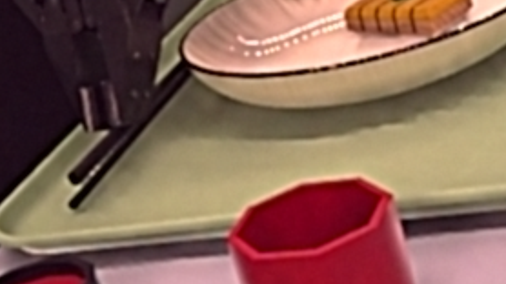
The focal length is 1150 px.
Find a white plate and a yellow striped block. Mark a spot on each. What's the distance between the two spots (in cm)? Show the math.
White plate: pixel (310, 55), depth ≈ 56.7 cm
Yellow striped block: pixel (370, 13), depth ≈ 55.7 cm
Difference in the image plane ≈ 3.4 cm
Depth difference = 56.7 − 55.7 = 1.0 cm
Total distance = √(difference in the image plane² + depth difference²) = √(3.4² + 1.0²) = 3.5 cm
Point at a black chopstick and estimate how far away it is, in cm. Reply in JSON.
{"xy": [102, 152], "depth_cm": 49.4}
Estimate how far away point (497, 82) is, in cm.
48.9
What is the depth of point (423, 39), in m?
0.54
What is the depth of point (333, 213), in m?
0.36
